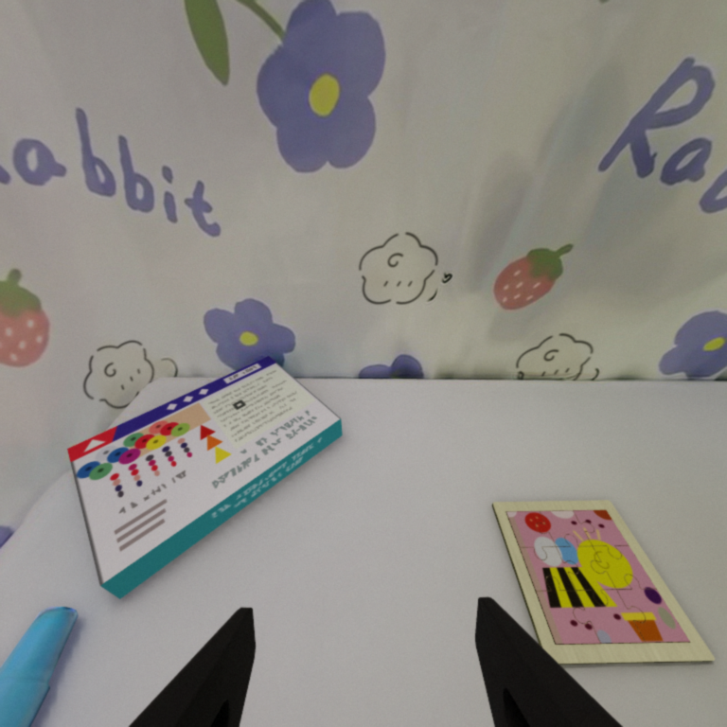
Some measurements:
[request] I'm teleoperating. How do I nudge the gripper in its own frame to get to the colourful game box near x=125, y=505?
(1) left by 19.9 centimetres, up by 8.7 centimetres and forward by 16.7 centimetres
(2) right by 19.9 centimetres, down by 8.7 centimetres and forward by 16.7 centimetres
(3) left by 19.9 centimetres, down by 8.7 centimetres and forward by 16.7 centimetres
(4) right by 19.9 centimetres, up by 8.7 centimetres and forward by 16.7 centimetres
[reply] (3) left by 19.9 centimetres, down by 8.7 centimetres and forward by 16.7 centimetres
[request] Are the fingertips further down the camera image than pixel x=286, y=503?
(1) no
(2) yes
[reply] (2) yes
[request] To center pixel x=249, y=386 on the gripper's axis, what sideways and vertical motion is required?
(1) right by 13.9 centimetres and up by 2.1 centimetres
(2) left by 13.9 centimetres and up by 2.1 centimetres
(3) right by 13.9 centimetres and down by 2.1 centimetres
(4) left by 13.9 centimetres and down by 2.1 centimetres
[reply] (4) left by 13.9 centimetres and down by 2.1 centimetres
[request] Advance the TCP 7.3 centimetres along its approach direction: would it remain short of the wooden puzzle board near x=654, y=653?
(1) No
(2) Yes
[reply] (2) Yes
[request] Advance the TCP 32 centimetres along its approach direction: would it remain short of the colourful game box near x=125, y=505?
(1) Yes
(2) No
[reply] (2) No
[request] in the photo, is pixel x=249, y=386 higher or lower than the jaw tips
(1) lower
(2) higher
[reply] (2) higher
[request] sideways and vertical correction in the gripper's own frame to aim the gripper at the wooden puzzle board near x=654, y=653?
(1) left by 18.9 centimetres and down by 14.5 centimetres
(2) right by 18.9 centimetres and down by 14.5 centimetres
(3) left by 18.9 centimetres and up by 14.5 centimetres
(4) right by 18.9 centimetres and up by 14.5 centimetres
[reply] (2) right by 18.9 centimetres and down by 14.5 centimetres
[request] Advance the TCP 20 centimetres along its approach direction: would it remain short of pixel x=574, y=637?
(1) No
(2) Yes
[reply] (1) No
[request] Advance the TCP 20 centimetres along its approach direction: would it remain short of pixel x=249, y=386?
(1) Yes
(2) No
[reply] (1) Yes
